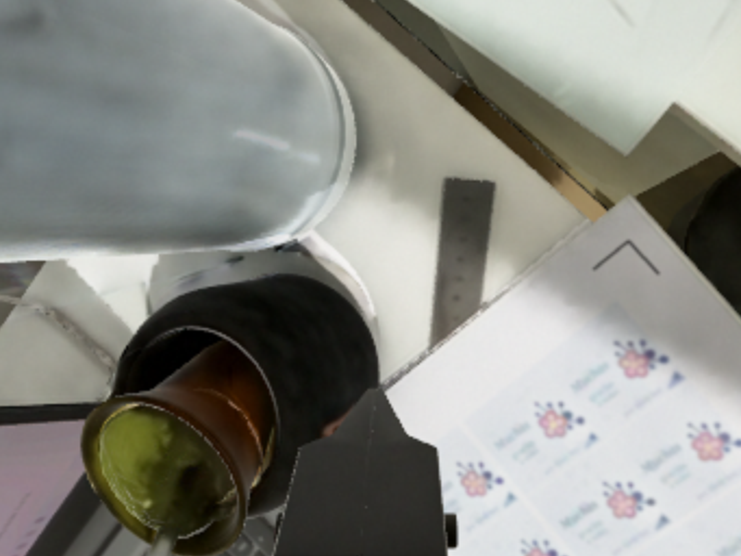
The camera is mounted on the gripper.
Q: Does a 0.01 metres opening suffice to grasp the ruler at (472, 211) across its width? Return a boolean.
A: false
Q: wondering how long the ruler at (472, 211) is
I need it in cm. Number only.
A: 7.8
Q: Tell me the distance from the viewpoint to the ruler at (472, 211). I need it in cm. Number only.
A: 29.1
